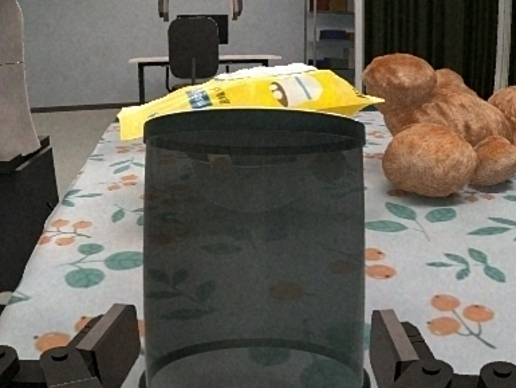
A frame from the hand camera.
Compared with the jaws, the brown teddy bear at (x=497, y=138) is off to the right.
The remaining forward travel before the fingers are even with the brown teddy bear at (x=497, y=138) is thirty-four centimetres.
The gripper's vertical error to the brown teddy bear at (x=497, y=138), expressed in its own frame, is five centimetres up.
